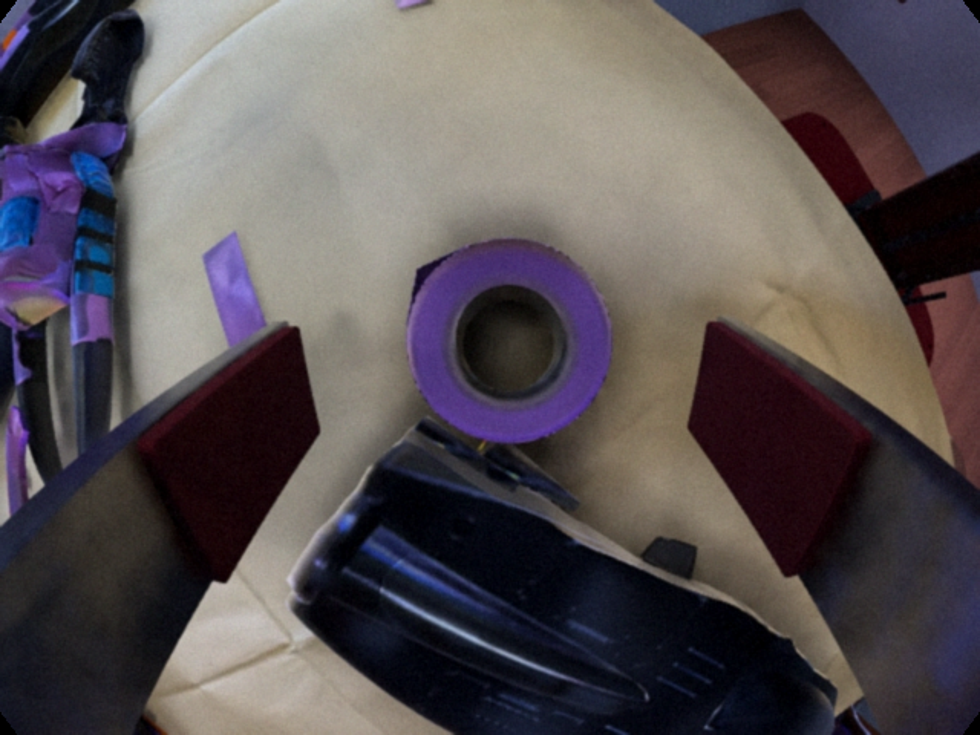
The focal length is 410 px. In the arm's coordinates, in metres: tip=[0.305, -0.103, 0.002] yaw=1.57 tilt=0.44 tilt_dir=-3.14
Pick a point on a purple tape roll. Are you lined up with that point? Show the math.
Purple tape roll: at (470, 271)
Going straight down, the gripper lands at: (503, 380)
Error right in the picture ≈ -0.007 m
Error up in the picture ≈ 0.023 m
Picture right, in the arm's axes = (cos(yaw), sin(yaw)) = (cos(1.57), sin(1.57)) = (0.001, 1.000)
Picture up, in the arm's axes = (-sin(yaw), cos(yaw)) = (-1.000, 0.001)
Move = error right × picture right + error up × picture up = -0.007 × (0.001, 1.000) + 0.023 × (-1.000, 0.001) = (-0.023, -0.007) m
Goal = tip + move = (0.305, -0.103) + (-0.023, -0.007) = (0.282, -0.110) m
Length of the move = √((-0.023)² + (-0.007)²) = 0.024 m
Lined up (within 0.02 m)? 0.024 ≥ 0.02, so no
